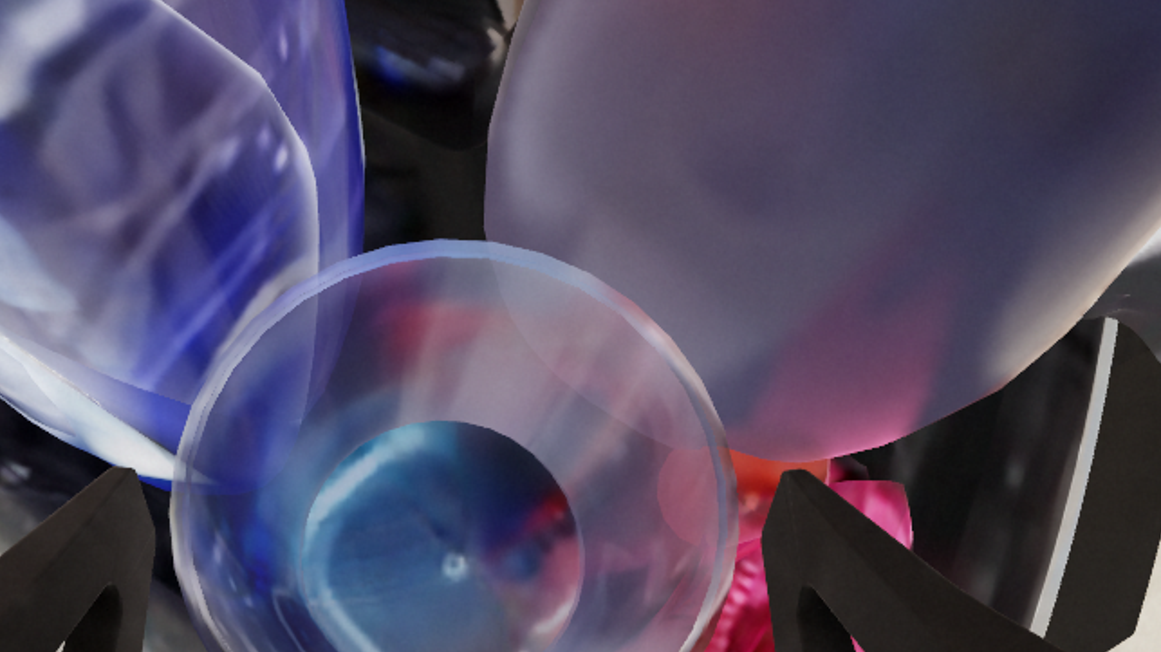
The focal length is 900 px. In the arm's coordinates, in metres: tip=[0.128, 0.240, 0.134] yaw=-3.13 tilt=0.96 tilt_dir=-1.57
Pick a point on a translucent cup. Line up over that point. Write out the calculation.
Translucent cup: pixel (427, 595)
Where the gripper would land: (453, 545)
Error right in the image ≈ -0.005 m
Error up in the image ≈ -0.010 m
Image right, in the arm's axes = (cos(yaw), sin(yaw)) = (cos(-3.13), sin(-3.13)) = (-1.000, -0.012)
Image up, in the arm's axes = (-sin(yaw), cos(yaw)) = (0.012, -1.000)
Move = error right · image right + error up · image up = -0.005 · (-1.000, -0.012) + (-0.010) · (0.012, -1.000) = (0.005, 0.010) m
New position = tip + move = (0.128, 0.240) + (0.005, 0.010) = (0.133, 0.250) m
Distance to move = √(0.005² + 0.010²) = 0.011 m
Lined up already (within 0.02 m)? 0.011 < 0.02, so yes
